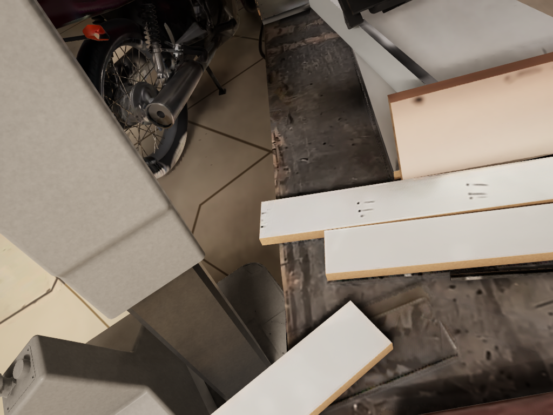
[request] At what distance from the camera does point [359, 55] appear?
[reply] 741 mm
[request] between point [431, 93] and point [457, 38] which is further from camera
[reply] Point [457, 38]
[request] Point [151, 6] closer than 800 mm to the lens?
[reply] Nope
[request] what's the real distance point [151, 6] to point [457, 38]
[reply] 1231 mm
[request] what depth is point [483, 66] at
[reply] 638 mm
[request] how far away is point [173, 405] from the camera in this shot
[reply] 802 mm
[request] How far from the camera would you say point [13, 200] is?
[reply] 420 mm
[request] How far is point [359, 55] from point [431, 93]?
[reply] 318 mm
